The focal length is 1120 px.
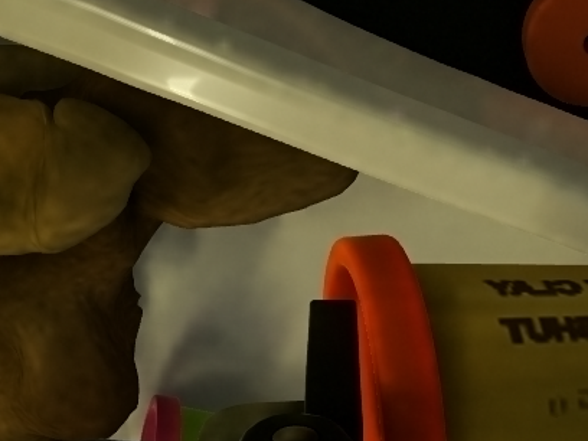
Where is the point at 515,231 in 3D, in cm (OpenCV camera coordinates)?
(6.7, 0.3, 33.5)

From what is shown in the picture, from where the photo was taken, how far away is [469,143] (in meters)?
0.22

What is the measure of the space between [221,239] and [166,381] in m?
0.06

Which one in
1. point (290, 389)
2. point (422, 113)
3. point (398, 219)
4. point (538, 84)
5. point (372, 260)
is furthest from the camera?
point (290, 389)

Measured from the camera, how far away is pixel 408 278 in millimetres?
146

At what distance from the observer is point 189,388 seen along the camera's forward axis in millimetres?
373

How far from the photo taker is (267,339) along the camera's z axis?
1.186 ft

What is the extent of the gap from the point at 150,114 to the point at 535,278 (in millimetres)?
144

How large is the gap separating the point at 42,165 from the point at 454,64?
11.8 centimetres

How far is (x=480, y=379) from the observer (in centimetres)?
14.3

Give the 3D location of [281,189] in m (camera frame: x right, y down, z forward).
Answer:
(-0.003, -0.008, 0.278)

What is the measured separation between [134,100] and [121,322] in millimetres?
76

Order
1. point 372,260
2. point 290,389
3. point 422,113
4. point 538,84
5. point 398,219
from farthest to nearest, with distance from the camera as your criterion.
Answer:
point 290,389 > point 398,219 > point 538,84 > point 422,113 > point 372,260

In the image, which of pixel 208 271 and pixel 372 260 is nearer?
pixel 372 260

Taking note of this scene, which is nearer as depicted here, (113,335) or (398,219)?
(113,335)

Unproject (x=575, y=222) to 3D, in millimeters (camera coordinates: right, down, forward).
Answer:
(57, 0, 225)

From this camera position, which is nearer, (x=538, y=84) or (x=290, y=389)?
(x=538, y=84)

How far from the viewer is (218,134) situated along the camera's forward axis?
0.925ft

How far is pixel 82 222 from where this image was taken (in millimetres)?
268

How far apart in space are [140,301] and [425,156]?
0.529 feet

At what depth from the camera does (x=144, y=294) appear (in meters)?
0.36

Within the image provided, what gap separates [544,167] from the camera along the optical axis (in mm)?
223

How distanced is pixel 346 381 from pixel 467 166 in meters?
0.09
